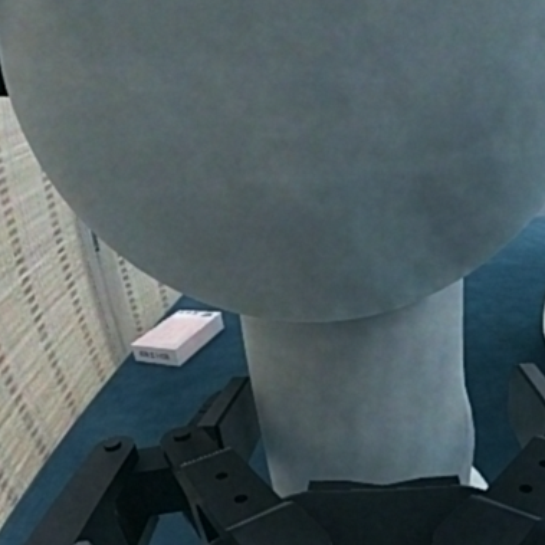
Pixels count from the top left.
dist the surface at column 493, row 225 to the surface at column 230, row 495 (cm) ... 6
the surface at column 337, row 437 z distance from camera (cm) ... 11
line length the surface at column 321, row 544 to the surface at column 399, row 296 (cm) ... 4
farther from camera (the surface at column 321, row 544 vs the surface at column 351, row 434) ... surface at column 351, row 434
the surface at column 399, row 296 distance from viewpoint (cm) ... 6
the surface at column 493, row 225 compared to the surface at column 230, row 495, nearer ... surface at column 493, row 225
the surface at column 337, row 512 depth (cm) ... 7
